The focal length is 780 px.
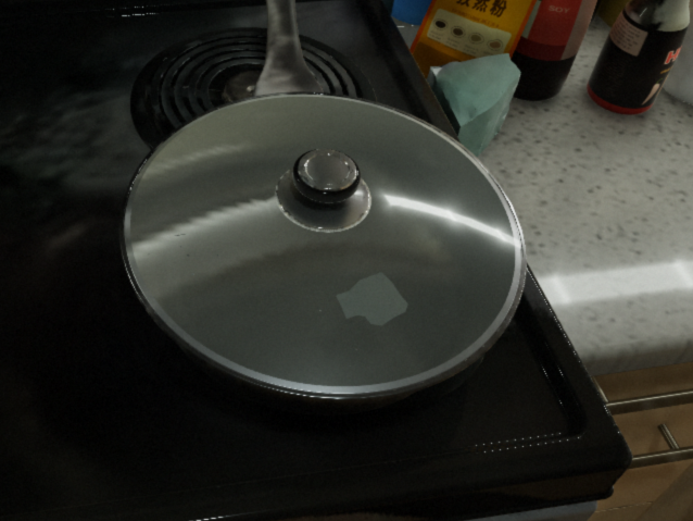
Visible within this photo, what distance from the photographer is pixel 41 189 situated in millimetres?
616

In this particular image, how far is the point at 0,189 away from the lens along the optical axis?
0.610m

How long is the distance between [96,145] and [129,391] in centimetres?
24.7

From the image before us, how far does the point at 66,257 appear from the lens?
0.577m

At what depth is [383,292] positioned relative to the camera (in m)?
0.477

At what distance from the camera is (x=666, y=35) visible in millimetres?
785

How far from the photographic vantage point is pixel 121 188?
629 millimetres

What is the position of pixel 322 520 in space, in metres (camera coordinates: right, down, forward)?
(-0.018, 0.154, 0.490)

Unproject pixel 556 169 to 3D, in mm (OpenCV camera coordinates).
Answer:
(198, -91, 792)

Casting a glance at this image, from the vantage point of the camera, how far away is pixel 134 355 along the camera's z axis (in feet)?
1.750

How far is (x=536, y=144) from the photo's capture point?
81.3 cm

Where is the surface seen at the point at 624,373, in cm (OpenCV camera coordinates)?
(24.3, 9.8, 76.9)

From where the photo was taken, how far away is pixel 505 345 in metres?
0.586

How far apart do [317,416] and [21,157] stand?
0.340 meters
